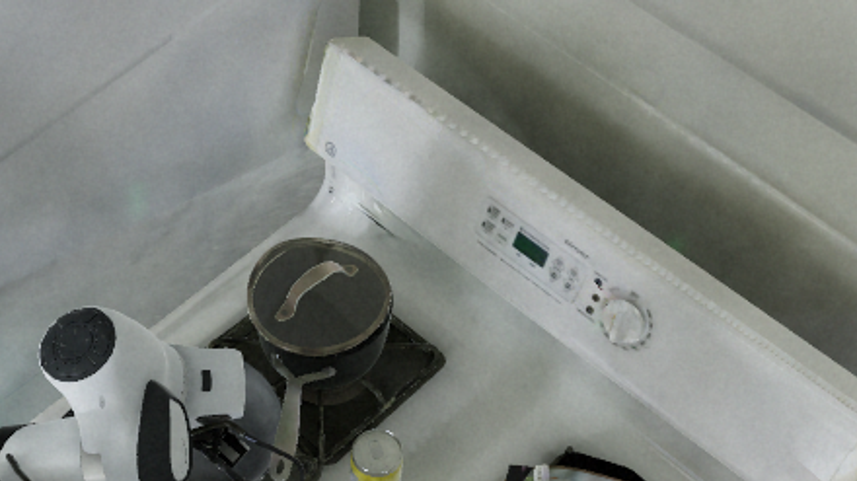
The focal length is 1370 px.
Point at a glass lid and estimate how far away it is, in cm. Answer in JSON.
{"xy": [310, 287], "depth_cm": 152.3}
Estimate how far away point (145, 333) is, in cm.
118.0
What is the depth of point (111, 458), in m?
1.130
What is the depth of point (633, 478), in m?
1.567
